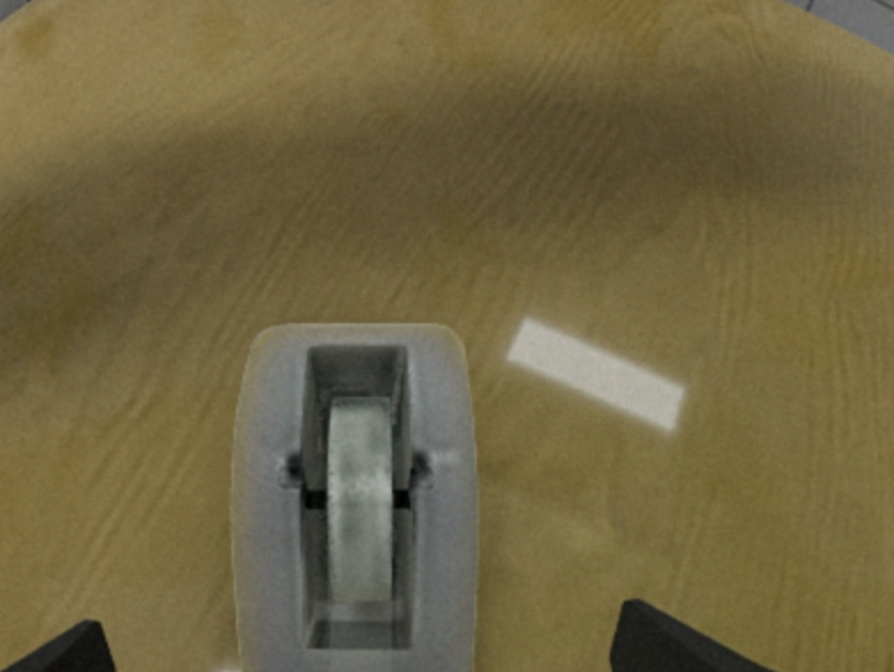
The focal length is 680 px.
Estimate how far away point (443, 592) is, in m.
0.140
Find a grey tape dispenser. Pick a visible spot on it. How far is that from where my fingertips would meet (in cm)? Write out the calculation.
Where the fingertips would meet: at (360, 648), depth ~ 10.8 cm
Grey tape dispenser: at (377, 485), depth ~ 12.5 cm
Ahead = object depth - fingertip depth = 12.5 - 10.8 = 1.7 cm
Right of the fingertips ~ 0.3 cm
Down from the fingertips ~ -2.6 cm
Total distance = sqrt(ahead**2 + right**2 + down**2) = sqrt(1.7**2 + 0.3**2 + (-2.6)**2) = 3.1 cm
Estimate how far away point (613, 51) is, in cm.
31.6
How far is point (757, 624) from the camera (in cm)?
16.9
